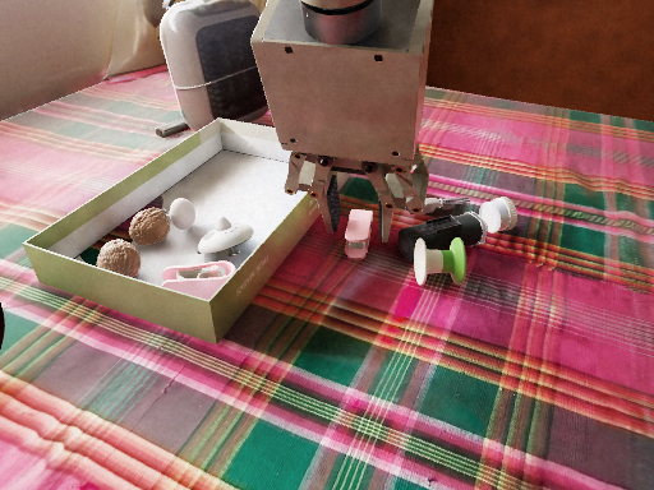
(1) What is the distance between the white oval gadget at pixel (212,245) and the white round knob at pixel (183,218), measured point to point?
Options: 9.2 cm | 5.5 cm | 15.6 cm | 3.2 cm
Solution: 5.5 cm
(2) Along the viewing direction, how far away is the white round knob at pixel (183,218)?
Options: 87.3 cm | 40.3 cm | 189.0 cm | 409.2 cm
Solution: 40.3 cm
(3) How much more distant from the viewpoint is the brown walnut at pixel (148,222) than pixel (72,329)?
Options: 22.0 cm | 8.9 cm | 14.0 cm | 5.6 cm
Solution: 5.6 cm
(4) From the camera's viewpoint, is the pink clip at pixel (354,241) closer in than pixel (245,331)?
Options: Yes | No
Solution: No
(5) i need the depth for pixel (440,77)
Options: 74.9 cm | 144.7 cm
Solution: 144.7 cm
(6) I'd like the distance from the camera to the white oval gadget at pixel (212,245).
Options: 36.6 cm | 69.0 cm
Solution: 36.6 cm
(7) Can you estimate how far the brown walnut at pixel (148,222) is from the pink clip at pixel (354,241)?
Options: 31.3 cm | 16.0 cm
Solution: 16.0 cm
